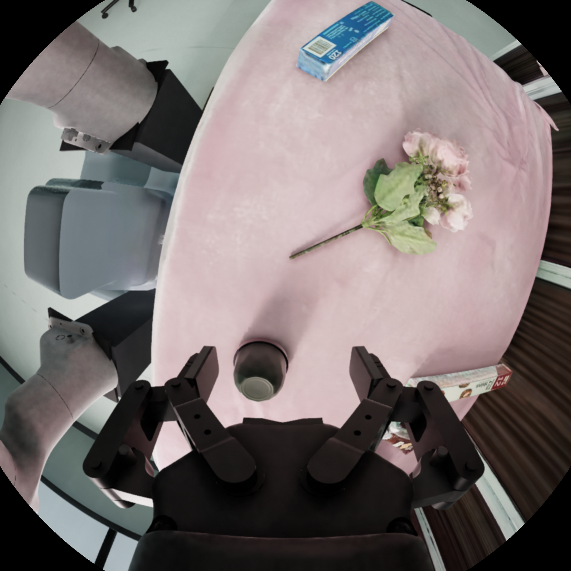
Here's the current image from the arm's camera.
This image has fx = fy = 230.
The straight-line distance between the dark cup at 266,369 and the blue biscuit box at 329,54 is 42 centimeters.
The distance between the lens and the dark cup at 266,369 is 28 centimeters.
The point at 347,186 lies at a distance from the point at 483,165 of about 28 centimeters.
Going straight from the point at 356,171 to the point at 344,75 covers 16 centimeters.
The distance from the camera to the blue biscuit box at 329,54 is 19 centimeters.
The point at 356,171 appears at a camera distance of 28 centimeters.
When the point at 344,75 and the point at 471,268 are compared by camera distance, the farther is the point at 471,268.
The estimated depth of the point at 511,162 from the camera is 26 centimeters.
